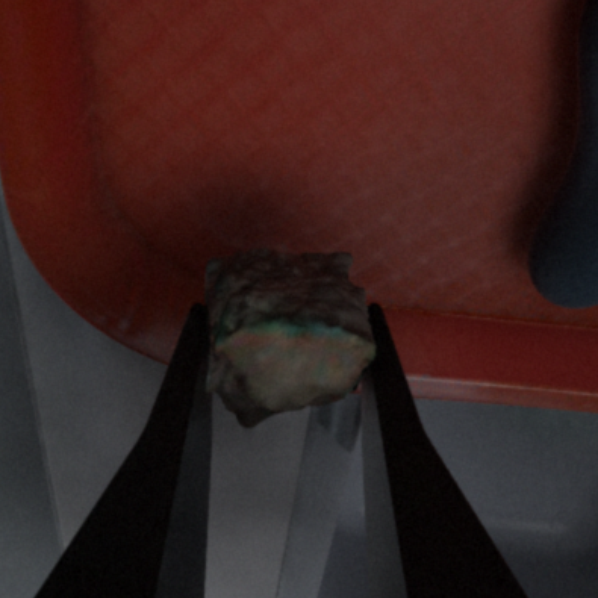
What's the camera depth reading for the grey brown rock at column 256, row 351? No need to be exact.
About 12 centimetres
Determine the distance from the grey brown rock at column 256, row 351 to the spot at pixel column 171, row 31. No need to be exact.
About 7 centimetres
What's the distance from my viewpoint to the spot at pixel column 171, row 31? No need to be exact.
About 15 centimetres
For this image, is the spot at pixel column 395, row 280 less than 9.6 centimetres away from the camera? (yes/no)
No
If you stretched a string from the spot at pixel column 395, row 280 straight to the spot at pixel column 582, row 320, how long would it be? No need to be exact.
About 5 centimetres
how far between the spot at pixel column 215, row 6 and the spot at pixel column 474, row 188
No need to be exact.
About 7 centimetres
Check which of the spot at pixel column 506, row 28 and the spot at pixel column 474, row 188 is farther from the camera.
The spot at pixel column 474, row 188
Estimate, in the real 3D scene, the distance from the spot at pixel column 506, row 28 to the spot at pixel column 292, row 32. No need to be exact.
About 4 centimetres
